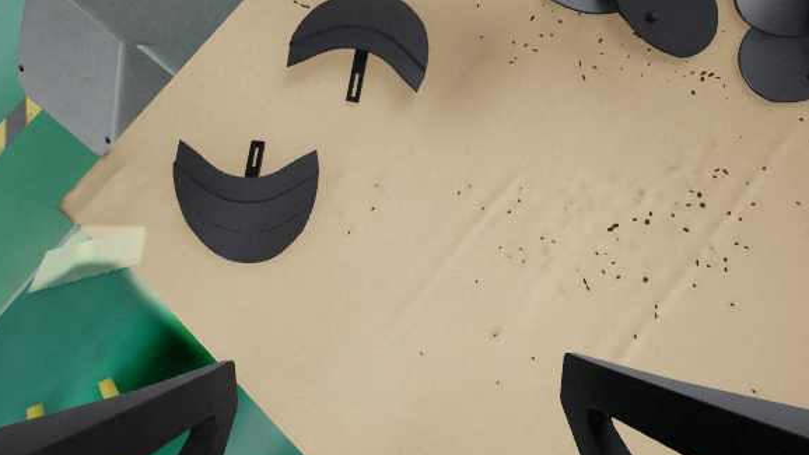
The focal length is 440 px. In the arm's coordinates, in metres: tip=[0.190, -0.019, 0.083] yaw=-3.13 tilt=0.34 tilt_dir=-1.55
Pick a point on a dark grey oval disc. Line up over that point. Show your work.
Dark grey oval disc: pixel (784, 65)
Where the gripper would land: (391, 321)
Gap right in the picture ≈ 0.226 m
Gap up in the picture ≈ 0.142 m
Picture right, in the arm's axes = (cos(yaw), sin(yaw)) = (cos(-3.13), sin(-3.13)) = (-1.000, -0.012)
Picture up, in the arm's axes = (-sin(yaw), cos(yaw)) = (0.012, -1.000)
Move = gap right × picture right + gap up × picture up = 0.226 × (-1.000, -0.012) + 0.142 × (0.012, -1.000) = (-0.224, -0.145) m
Goal = tip + move = (0.190, -0.019) + (-0.224, -0.145) = (-0.034, -0.164) m
Distance to move = √((-0.224)² + (-0.145)²) = 0.267 m
Lined up before the move (within 0.02 m)? 0.267 ≥ 0.02, so no
